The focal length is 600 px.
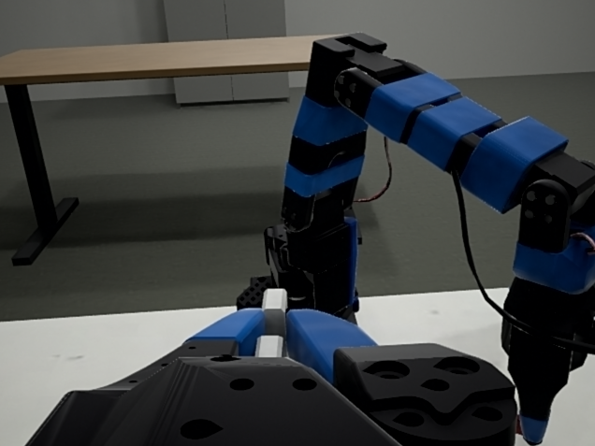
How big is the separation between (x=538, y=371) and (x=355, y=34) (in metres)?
0.242

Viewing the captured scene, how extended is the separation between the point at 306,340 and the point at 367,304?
46.5cm

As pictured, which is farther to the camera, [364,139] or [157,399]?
[364,139]

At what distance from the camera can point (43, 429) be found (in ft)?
0.270

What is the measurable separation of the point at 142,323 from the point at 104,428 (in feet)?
1.688

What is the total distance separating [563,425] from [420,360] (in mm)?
402

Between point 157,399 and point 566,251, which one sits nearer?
point 157,399

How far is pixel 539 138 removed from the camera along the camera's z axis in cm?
32.2

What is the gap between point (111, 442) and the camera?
0.241 ft

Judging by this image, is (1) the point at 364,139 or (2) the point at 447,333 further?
(2) the point at 447,333

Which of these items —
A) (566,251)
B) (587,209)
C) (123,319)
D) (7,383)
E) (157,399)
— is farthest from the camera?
(123,319)

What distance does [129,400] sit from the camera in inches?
3.34

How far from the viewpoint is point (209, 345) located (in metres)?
0.126

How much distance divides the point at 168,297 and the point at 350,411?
2.063 m

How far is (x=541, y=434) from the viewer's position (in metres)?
0.359

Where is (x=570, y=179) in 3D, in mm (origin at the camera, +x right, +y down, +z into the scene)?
(139, -22, 303)

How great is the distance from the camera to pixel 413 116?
1.114 ft

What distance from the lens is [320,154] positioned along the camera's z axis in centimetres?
41.0

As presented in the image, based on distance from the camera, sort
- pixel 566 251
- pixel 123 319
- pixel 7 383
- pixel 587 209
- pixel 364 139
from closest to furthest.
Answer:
pixel 566 251, pixel 587 209, pixel 364 139, pixel 7 383, pixel 123 319

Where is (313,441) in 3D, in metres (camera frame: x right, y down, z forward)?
(0.002, 0.024, 0.065)

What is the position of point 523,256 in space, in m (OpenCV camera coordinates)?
(0.120, 0.018, 0.316)

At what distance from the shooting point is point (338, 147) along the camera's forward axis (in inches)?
16.54

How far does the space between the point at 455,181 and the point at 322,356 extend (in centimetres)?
22.2
